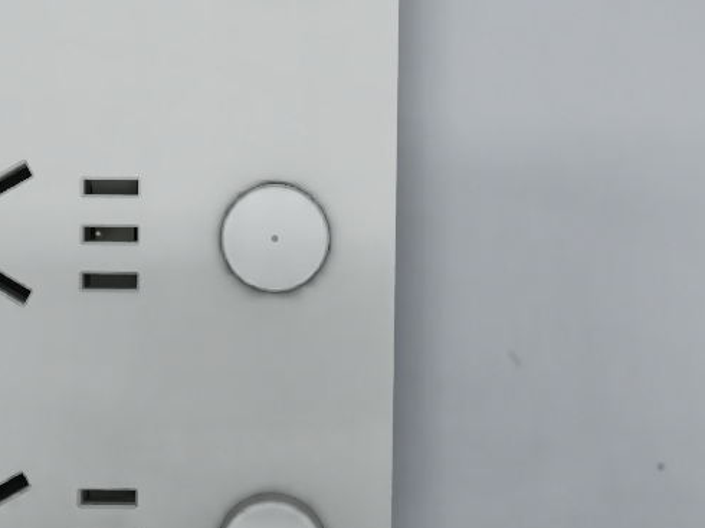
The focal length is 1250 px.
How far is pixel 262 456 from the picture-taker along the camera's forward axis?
170 mm

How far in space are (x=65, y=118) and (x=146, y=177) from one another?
0.53 inches

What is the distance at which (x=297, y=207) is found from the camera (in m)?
0.166

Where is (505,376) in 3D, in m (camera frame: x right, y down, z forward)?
(0.024, 0.018, 0.201)

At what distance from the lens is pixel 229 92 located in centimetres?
16.7

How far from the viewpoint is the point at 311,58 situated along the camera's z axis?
167mm

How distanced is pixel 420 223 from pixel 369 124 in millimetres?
35

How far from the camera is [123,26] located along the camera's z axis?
0.165 m

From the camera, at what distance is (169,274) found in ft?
0.550

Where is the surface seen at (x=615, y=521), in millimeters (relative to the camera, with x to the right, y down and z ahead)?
(42, 41, 203)

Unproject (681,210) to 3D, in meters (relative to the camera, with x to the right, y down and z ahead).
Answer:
(0.052, -0.009, 0.200)

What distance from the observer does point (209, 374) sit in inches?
6.64

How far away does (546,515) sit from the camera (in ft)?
0.665

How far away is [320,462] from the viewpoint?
17.0 centimetres
